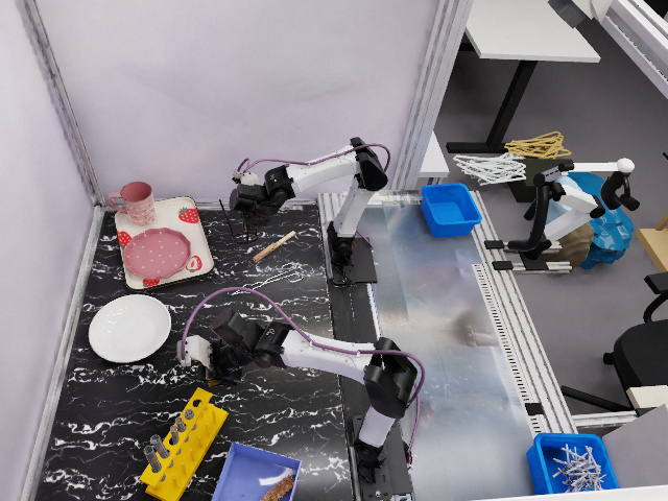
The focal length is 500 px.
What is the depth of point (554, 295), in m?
2.604
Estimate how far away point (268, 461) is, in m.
1.198
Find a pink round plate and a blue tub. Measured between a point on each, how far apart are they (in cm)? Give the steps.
Pink round plate: pixel (164, 257), depth ~ 154.1 cm
Blue tub: pixel (448, 199), depth ~ 182.6 cm
Gap in the image plane ~ 95.7 cm
Depth gap = 182.6 - 154.1 = 28.5 cm
Total distance = sqrt(gap in the image plane**2 + depth gap**2) = sqrt(95.7**2 + 28.5**2) = 99.9 cm
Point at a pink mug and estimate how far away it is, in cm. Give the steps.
Position in the image: (139, 216)
Opposite edges: (124, 185), (147, 225)
Size in pixels = sqrt((147 - 124)**2 + (225 - 185)**2) = 46 px
Real size ~ 13.9 cm
Distance from the camera = focal length * real size / size in pixels = 500 * 13.9 / 46 = 151.1 cm
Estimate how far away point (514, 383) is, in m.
1.403
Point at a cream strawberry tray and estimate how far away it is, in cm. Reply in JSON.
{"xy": [169, 215], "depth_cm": 166.2}
